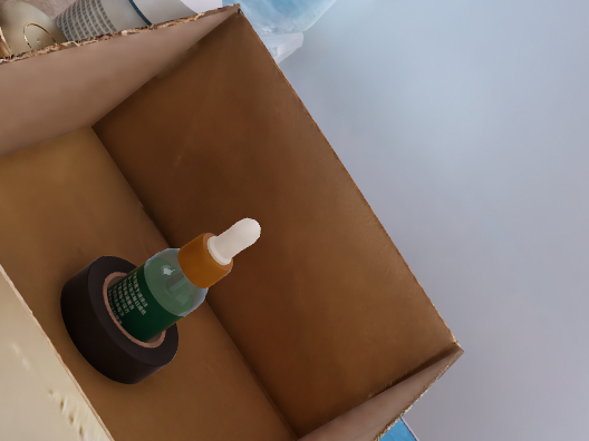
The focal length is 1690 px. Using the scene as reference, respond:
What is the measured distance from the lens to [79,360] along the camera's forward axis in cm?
76.4

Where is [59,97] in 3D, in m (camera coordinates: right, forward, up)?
(-0.106, 0.762, 0.056)

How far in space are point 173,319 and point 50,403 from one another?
19.6cm

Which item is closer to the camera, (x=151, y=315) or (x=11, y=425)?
(x=11, y=425)

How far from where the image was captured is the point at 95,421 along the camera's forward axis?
0.57 m

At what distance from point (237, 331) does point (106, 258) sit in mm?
108

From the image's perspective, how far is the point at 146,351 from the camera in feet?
2.54

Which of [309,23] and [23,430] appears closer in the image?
[23,430]

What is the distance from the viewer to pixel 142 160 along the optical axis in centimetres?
87.0

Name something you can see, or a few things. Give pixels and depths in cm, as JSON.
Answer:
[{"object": "black tape roll", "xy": [96, 315], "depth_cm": 75.9}]

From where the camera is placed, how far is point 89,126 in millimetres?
875

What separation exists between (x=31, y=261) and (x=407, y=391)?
0.606 ft

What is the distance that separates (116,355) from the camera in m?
0.76

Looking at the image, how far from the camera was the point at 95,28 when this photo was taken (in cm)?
82.9

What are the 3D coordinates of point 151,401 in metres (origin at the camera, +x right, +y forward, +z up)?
(-0.067, 0.789, -0.085)

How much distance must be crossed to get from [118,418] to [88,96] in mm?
154

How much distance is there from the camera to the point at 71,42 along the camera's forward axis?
0.69 meters

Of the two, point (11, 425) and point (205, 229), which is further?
point (205, 229)
